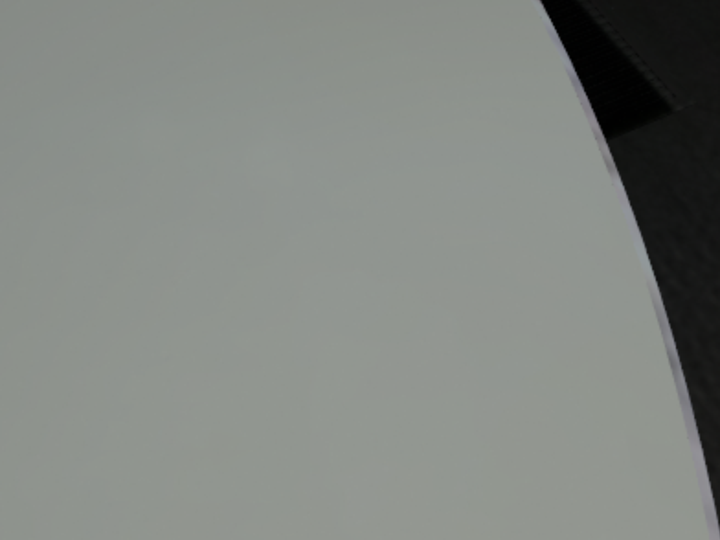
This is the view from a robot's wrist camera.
<question>Is the surface at (489, 39) nearer to the point the photo was taken from than the surface at (179, 326)?</question>
<answer>no</answer>
<question>Looking at this photo, what's the depth of the surface at (355, 425)? Answer in m. No need to be exact. Reply in plain English.</question>
<answer>Relative to the camera, the surface at (355, 425) sits at a depth of 0.22 meters.</answer>
<question>Is it the case that the surface at (618, 98) lies farther from the camera than the surface at (298, 237)?</question>
<answer>yes</answer>
<question>What's the z-distance of the surface at (258, 57) from the camera? Answer in m. No need to be exact. Reply in plain English.</question>
<answer>The estimated depth of the surface at (258, 57) from the camera is 0.27 meters.</answer>
<question>From this vantage point, how far off is the surface at (315, 502)? Answer in m. No need to be exact. Reply in plain English.</question>
<answer>The surface at (315, 502) has a depth from the camera of 0.21 meters.</answer>
<question>Using depth, how far is the surface at (489, 39) from the surface at (355, 425)? Answer in m. No need to be exact. Reply in plain English.</question>
<answer>The 3D distance between the surface at (489, 39) and the surface at (355, 425) comes to 0.10 meters.</answer>
